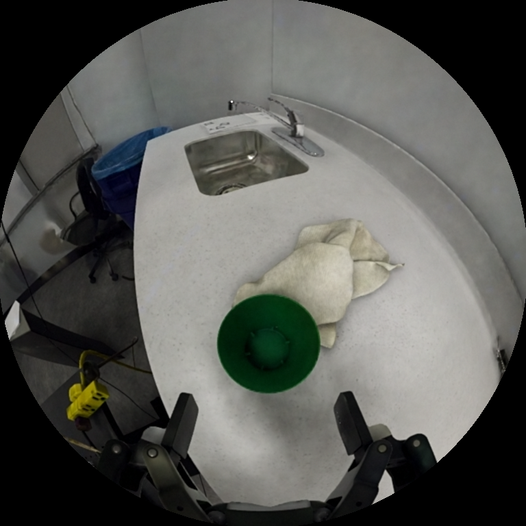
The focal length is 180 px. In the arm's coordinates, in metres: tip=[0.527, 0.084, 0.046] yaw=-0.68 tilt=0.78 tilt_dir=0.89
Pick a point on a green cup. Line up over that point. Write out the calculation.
Green cup: pixel (259, 346)
Spot straight below the gripper: (266, 384)
Offset right in the image ≈ -0.007 m
Offset up in the image ≈ 0.038 m
Image right, in the arm's axes = (cos(yaw), sin(yaw)) = (cos(-0.68), sin(-0.68)) = (0.778, -0.629)
Image up, in the arm's axes = (-sin(yaw), cos(yaw)) = (0.629, 0.778)
Move = offset right × image right + offset up × image up = -0.007 × (0.778, -0.629) + 0.038 × (0.629, 0.778) = (0.018, 0.034) m
Goal = tip + move = (0.527, 0.084) + (0.018, 0.034) = (0.545, 0.118) m
Length of the move = √(0.018² + 0.034²) = 0.038 m
Lined up to begin with (within 0.02 m)? 0.038 ≥ 0.02, so no
